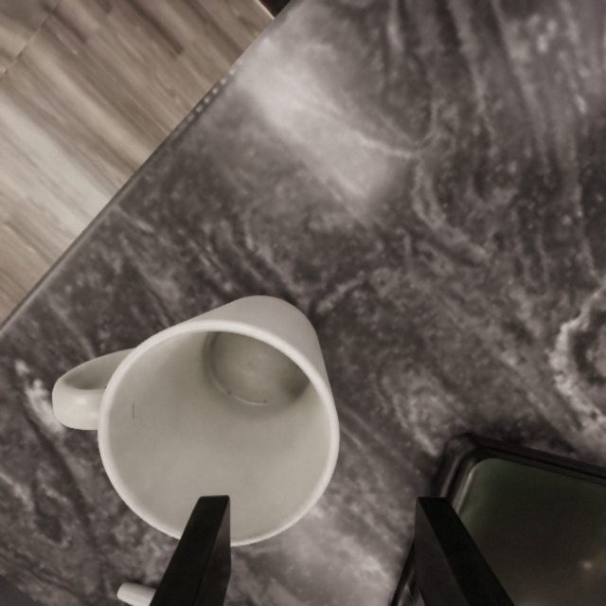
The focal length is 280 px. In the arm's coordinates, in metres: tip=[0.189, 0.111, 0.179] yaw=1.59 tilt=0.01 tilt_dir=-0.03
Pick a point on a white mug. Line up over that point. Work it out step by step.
White mug: pixel (193, 399)
Where the gripper would land: (310, 367)
Gap right in the image ≈ -0.065 m
Gap up in the image ≈ -0.010 m
Image right, in the arm's axes = (cos(yaw), sin(yaw)) = (cos(1.59), sin(1.59)) = (-0.019, 1.000)
Image up, in the arm's axes = (-sin(yaw), cos(yaw)) = (-1.000, -0.019)
Move = gap right × image right + gap up × image up = -0.065 × (-0.019, 1.000) + (-0.010) × (-1.000, -0.019) = (0.011, -0.065) m
Target = tip + move = (0.189, 0.111) + (0.011, -0.065) = (0.200, 0.046) m
Distance to move = √(0.011² + (-0.065)²) = 0.066 m
Lined up to begin with (within 0.02 m)? 0.066 ≥ 0.02, so no
